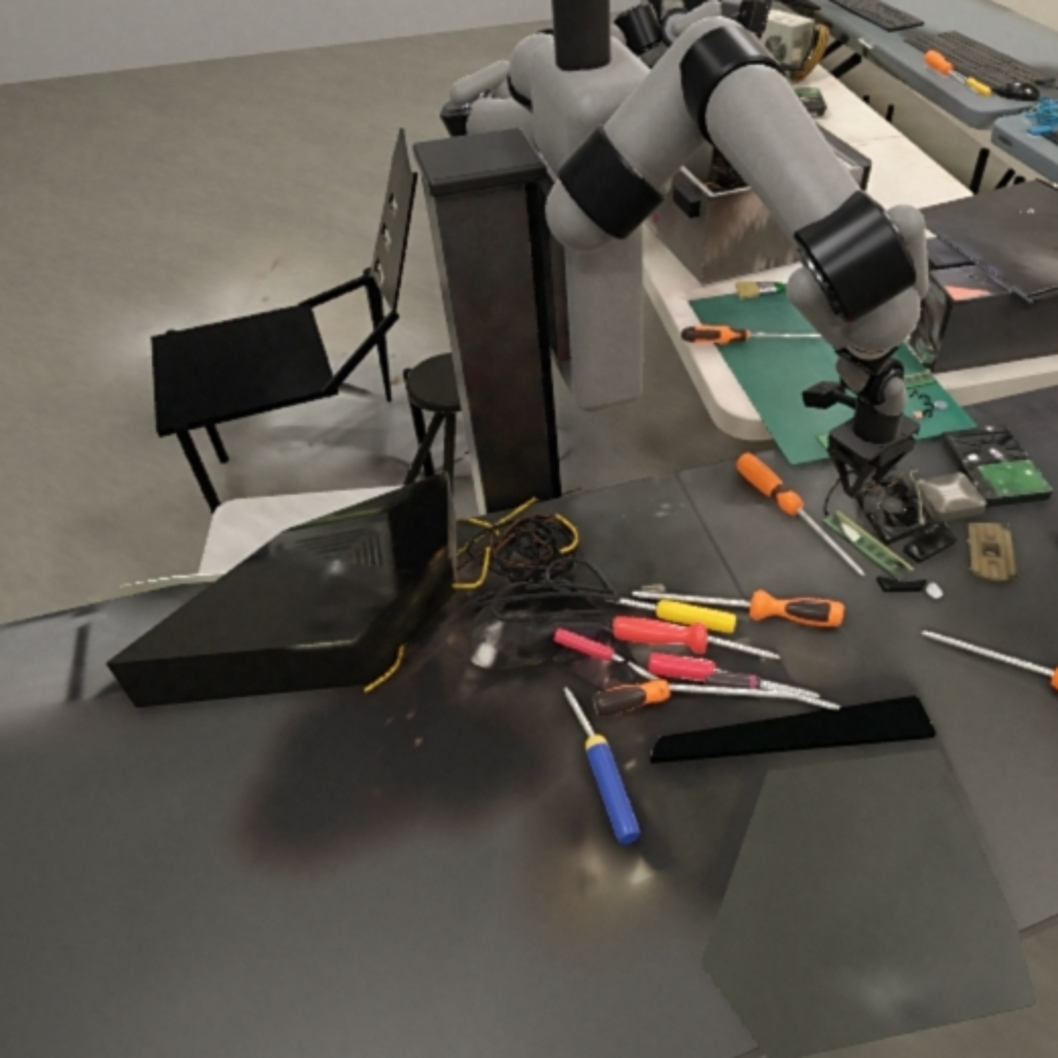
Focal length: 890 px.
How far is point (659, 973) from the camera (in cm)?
81.7
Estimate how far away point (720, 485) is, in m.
1.286
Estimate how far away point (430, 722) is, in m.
1.010
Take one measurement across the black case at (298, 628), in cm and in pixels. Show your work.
Physical span ≈ 19.3 cm
Opposite edges: (267, 543), (320, 688)
Span in pixels = √((320 − 267)² + (688 − 543)²) = 154 px
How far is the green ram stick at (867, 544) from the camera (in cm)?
121.4
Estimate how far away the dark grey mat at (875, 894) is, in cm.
88.7
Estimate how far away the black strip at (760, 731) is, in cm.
100.1
